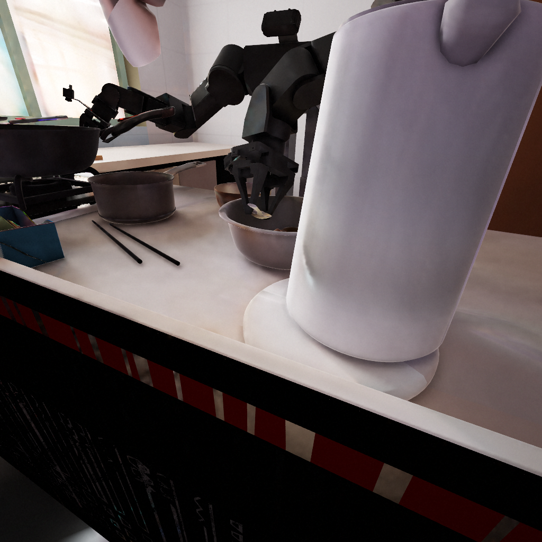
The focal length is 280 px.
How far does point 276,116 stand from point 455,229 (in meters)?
0.36

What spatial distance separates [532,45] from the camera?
0.14 meters

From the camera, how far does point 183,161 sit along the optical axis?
1.82 metres

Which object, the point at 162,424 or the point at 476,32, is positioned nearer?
the point at 476,32

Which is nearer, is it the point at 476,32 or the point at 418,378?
the point at 476,32

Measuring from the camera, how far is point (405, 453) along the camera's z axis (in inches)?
6.71

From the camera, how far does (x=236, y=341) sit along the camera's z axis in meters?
0.22

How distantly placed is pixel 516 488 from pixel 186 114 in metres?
1.28

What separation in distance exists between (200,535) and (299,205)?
0.55 m

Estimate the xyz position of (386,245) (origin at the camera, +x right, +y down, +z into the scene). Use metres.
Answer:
(0.077, -0.017, 0.187)

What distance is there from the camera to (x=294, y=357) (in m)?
0.23

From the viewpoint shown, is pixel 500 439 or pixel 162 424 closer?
pixel 500 439

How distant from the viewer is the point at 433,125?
155 mm

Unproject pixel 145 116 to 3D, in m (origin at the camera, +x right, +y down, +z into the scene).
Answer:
(-0.336, -0.415, 0.748)

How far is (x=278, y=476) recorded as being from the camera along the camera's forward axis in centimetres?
36.6

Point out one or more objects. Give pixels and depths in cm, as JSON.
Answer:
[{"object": "white electric kettle", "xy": [395, 239], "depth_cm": 18.3}, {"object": "black pan", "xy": [51, 159], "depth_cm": 57.4}, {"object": "dark grey saucepan", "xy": [117, 188], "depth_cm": 51.4}]

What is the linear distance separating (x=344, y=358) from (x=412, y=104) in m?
0.18

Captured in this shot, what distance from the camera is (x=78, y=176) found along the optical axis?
95.2 cm
